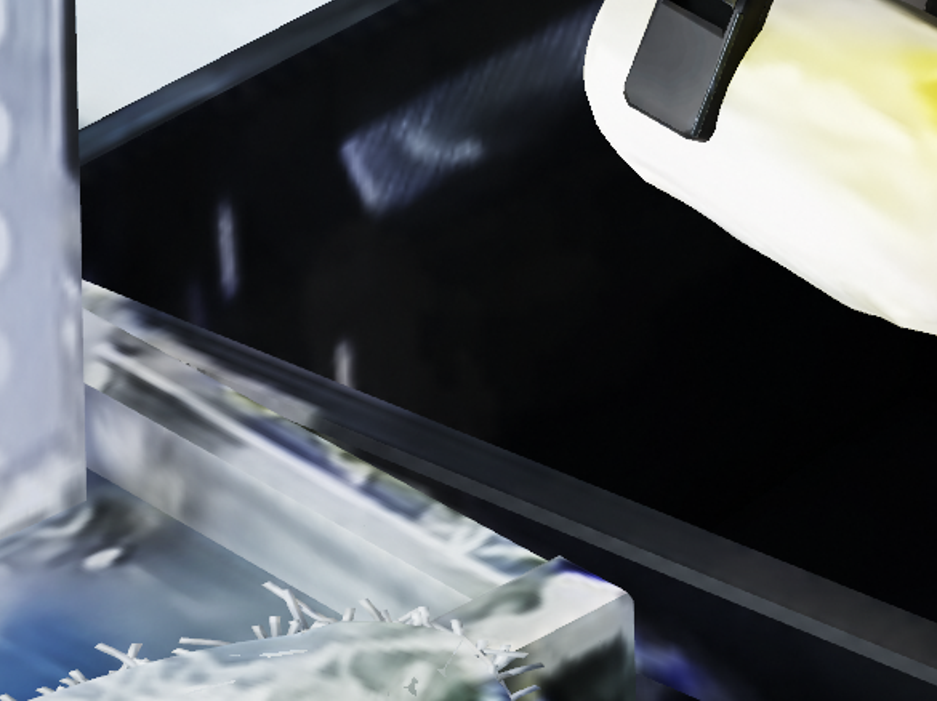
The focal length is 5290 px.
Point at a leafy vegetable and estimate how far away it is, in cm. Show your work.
Location: (921, 210)
Edge pixels: (786, 268), (917, 8)
Size in the image = √((917 − 786)² + (268 − 8)²) = 291 px
Real size ≈ 5.4 cm
Distance from the camera = focal length × real size / size in the image = 5290 × 5.4 / 291 = 98.2 cm
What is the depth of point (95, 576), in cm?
102.7
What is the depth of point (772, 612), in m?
1.015
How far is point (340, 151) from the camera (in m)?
1.256
